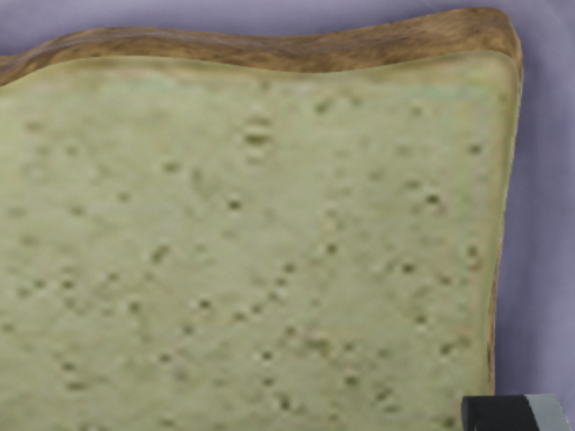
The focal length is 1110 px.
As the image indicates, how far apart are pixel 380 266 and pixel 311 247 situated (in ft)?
0.048

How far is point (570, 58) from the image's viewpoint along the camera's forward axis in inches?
8.83

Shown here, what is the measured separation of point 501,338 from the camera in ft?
0.859

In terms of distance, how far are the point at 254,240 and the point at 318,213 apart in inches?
0.55

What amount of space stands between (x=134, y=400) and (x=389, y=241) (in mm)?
65

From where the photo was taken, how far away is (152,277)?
22.6 cm

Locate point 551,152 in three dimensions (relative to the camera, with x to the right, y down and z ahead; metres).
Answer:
(0.057, -0.014, 0.240)

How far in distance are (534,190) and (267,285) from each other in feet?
0.214

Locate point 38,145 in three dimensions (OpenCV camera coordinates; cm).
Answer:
(-4.9, -1.4, 21.5)

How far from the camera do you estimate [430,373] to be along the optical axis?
23.5 centimetres

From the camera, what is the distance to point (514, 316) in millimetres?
259

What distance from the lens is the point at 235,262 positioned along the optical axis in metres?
0.225

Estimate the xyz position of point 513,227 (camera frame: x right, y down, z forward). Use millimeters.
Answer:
(51, 3, 252)

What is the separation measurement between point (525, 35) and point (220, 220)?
7.2cm

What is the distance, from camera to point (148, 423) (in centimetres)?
23.8

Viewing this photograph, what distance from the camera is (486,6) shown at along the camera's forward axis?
224 mm

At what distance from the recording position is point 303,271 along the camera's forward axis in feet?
0.741

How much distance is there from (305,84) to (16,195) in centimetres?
6.1
